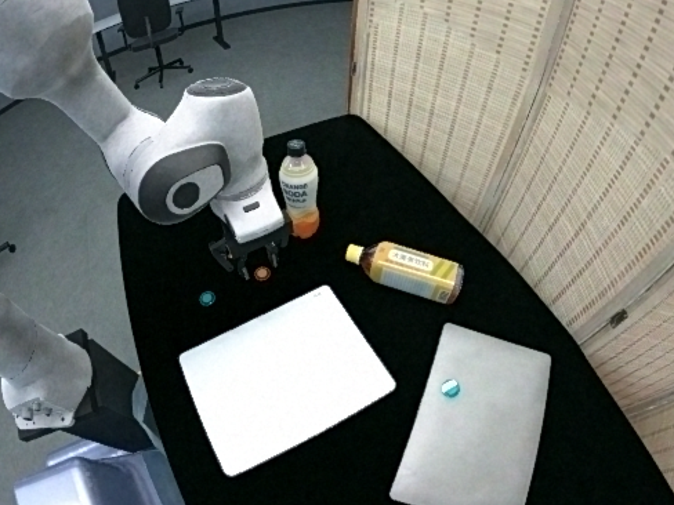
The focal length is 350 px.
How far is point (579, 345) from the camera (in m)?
0.568
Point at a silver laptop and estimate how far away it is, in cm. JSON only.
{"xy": [488, 462], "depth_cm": 43.4}
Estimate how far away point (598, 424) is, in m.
0.473
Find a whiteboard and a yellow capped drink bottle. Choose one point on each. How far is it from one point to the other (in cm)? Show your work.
Whiteboard: at (250, 404), depth ~ 48.1 cm
Yellow capped drink bottle: at (441, 283), depth ~ 56.4 cm
Gap in the image plane ~ 35.3 cm
Depth gap = 56.4 - 48.1 = 8.3 cm
Straight-line distance = sqrt(gap in the image plane**2 + depth gap**2) = sqrt(35.3**2 + 8.3**2) = 36.3 cm
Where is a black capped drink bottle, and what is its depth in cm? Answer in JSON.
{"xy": [305, 182], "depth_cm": 55.4}
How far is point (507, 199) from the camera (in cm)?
83.7
